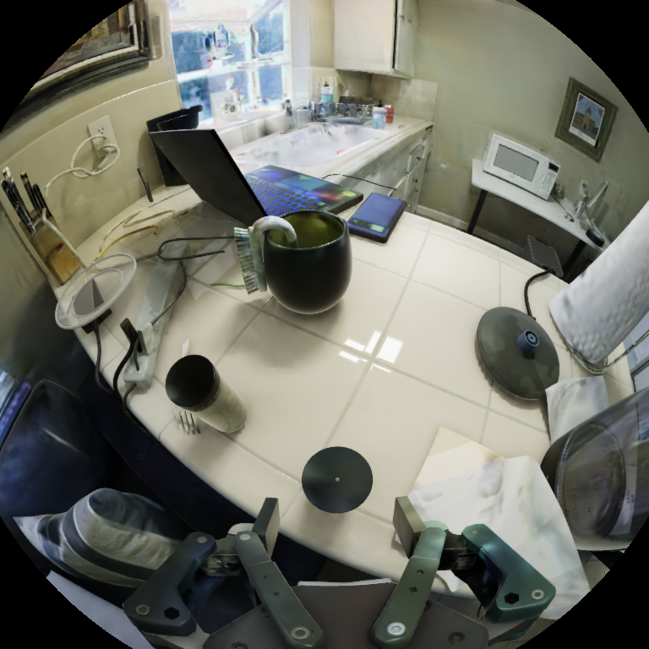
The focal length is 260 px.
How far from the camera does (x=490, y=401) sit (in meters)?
0.251

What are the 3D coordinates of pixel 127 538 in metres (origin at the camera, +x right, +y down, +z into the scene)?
(-0.349, 0.379, 0.248)

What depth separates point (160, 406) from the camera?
0.815ft

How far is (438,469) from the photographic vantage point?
0.210m

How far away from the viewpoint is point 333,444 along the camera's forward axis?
0.233 m

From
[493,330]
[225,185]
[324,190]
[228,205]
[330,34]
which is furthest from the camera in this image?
[330,34]

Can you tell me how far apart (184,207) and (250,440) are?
58.4 centimetres

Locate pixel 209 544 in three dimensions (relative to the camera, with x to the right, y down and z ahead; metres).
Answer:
(-0.048, 0.092, 0.073)

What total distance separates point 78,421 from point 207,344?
0.547 metres

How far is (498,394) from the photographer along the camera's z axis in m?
0.255

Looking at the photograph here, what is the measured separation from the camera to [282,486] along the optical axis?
0.208m

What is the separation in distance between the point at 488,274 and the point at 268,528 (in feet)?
1.506

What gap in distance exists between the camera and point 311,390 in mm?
268

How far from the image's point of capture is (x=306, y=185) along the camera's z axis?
52.4 centimetres

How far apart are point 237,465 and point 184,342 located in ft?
0.557

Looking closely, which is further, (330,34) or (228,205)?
(330,34)

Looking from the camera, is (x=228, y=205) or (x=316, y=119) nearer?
(x=228, y=205)
